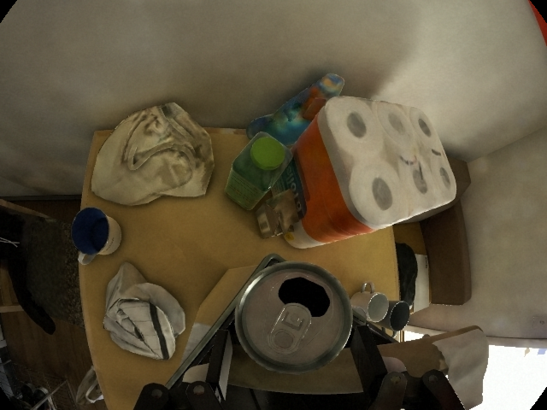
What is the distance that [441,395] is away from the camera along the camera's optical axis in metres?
0.054

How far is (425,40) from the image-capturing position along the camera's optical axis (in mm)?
290

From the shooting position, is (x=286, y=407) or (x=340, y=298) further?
(x=286, y=407)

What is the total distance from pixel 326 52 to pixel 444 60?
0.284 meters

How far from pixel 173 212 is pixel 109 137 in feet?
0.770

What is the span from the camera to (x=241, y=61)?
0.372 m

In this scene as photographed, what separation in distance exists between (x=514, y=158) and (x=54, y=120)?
1814 millimetres

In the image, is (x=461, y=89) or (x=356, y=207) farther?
(x=461, y=89)

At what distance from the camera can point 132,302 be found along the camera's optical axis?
33.9 cm

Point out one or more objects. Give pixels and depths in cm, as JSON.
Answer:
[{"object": "small brown cardboard box", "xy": [272, 215], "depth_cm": 42.5}, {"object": "can", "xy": [276, 309], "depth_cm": 9.6}, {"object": "gray blue mug", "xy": [391, 323], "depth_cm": 53.4}, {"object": "green bottle", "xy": [241, 180], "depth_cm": 40.4}, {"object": "white striped towel", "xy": [160, 318], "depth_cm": 36.6}, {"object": "cream cloth bag", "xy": [147, 150], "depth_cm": 40.6}]

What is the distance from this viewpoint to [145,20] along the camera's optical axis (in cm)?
23.7

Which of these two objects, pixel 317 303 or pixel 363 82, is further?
pixel 363 82

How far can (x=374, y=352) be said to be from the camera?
91mm

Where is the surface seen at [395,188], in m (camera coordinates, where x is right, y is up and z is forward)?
(0.182, 0.025, 0.305)

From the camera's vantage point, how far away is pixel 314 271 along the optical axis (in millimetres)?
106

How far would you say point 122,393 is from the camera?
0.324m

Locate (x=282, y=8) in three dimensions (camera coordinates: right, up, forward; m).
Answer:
(0.014, 0.309, 0.261)

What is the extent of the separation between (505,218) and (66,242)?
6.444 ft
